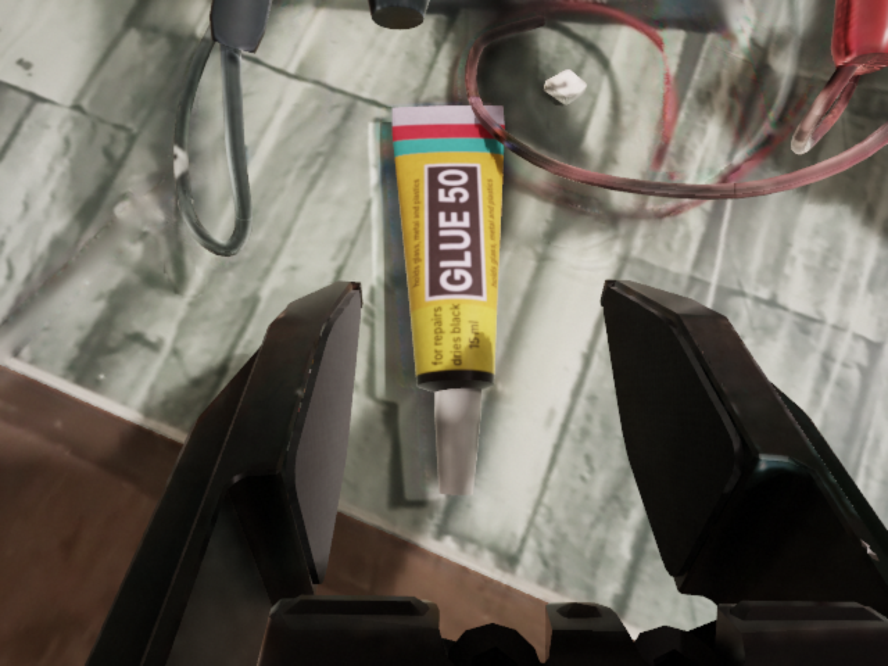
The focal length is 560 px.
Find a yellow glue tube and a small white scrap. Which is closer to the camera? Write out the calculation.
Yellow glue tube: pixel (447, 311), depth: about 13.8 cm
Small white scrap: pixel (565, 92), depth: about 16.5 cm
Depths: 13.8 < 16.5
Answer: yellow glue tube
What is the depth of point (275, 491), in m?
0.060
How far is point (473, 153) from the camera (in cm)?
15.6
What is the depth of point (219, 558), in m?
0.055
